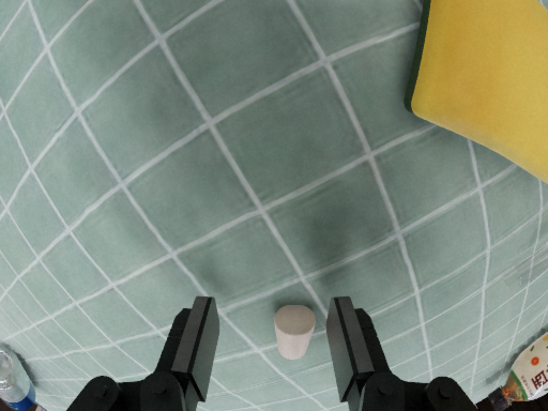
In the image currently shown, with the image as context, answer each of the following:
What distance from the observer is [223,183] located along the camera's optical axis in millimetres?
102

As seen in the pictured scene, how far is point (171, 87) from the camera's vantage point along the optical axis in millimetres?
87

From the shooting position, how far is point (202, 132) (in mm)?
94

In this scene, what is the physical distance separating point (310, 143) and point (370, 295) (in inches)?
3.10

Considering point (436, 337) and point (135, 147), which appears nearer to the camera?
point (135, 147)

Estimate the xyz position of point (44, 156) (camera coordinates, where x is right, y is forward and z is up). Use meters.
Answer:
(-0.112, 0.095, 0.024)

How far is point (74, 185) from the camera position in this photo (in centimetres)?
10.1

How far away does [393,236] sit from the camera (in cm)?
10.9

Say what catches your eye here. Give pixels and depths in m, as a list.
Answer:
- small pale pink cylinder (288, 337): 0.110 m

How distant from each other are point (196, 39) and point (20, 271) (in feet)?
0.636

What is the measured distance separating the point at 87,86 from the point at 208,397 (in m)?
0.219

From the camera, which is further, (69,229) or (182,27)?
(69,229)

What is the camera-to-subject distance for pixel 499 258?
0.372 ft

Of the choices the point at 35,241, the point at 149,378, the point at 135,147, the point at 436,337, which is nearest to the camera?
the point at 149,378

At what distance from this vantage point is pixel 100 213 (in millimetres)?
107

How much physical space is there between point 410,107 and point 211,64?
0.241 feet

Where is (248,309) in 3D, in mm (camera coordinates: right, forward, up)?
(-13, 127, -52)

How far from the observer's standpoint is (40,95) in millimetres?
83
